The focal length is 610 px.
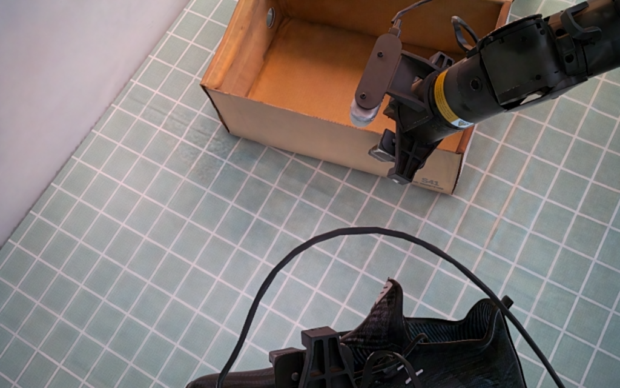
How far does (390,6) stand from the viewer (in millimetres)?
799

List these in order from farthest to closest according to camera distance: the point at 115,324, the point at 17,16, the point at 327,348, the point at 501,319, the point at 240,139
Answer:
the point at 240,139 > the point at 115,324 > the point at 17,16 > the point at 501,319 > the point at 327,348

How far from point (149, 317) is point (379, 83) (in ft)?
1.39

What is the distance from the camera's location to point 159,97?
88.3cm

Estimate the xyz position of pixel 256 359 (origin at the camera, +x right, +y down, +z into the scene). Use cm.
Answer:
(-6.4, 19.7, 72.8)

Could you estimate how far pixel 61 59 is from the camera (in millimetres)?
783

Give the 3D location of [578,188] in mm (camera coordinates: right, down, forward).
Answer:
(331, -7, 750)

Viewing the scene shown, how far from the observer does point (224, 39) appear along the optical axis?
749mm

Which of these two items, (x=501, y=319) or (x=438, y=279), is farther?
(x=438, y=279)

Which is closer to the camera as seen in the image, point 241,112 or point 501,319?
point 501,319

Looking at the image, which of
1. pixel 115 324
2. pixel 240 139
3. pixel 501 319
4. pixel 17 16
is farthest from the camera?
pixel 240 139

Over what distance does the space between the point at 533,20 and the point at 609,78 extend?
0.40 m

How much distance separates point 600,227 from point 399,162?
0.30 meters

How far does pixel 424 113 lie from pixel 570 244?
0.30 metres

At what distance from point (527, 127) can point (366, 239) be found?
0.840 feet

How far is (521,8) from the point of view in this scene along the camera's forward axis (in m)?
0.86

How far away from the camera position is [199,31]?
91.6 centimetres

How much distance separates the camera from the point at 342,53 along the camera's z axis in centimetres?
86.3

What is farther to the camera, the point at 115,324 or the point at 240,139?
the point at 240,139

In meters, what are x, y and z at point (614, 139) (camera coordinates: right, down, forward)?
(0.383, -0.068, 0.766)

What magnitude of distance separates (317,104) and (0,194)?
1.426ft

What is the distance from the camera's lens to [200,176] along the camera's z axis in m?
0.83

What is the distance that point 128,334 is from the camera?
2.495ft
